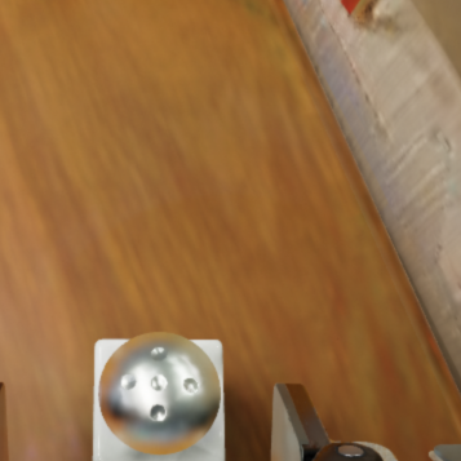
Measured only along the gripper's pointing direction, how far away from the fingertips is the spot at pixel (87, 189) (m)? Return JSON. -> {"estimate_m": 0.075}
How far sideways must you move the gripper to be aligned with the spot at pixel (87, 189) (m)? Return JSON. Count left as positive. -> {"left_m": 0.016}
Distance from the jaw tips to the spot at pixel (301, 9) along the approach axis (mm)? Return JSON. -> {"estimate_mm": 137}
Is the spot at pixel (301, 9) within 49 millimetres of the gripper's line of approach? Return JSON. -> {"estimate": false}
